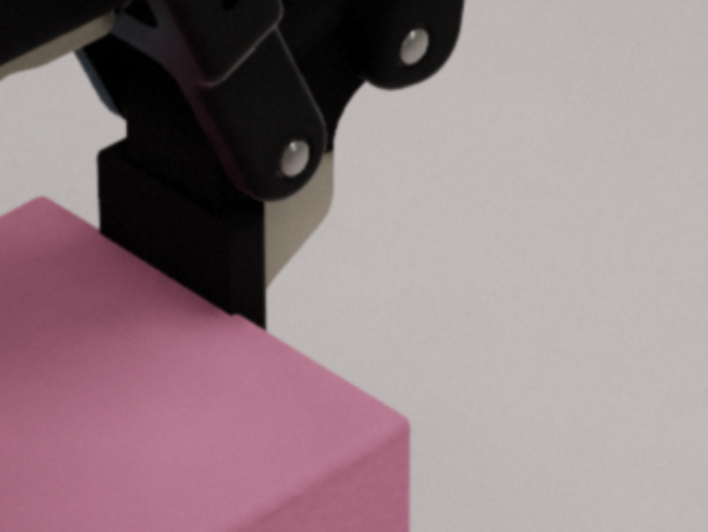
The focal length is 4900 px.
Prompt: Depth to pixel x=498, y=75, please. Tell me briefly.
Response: Maybe 29.2 inches.

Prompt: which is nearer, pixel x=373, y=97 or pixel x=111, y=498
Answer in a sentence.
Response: Pixel x=111, y=498 is closer.

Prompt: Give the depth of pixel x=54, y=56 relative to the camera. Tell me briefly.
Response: Somewhere near 19.8 inches.

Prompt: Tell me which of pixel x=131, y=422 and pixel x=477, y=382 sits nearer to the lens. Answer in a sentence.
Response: Pixel x=131, y=422 is the nearer one.

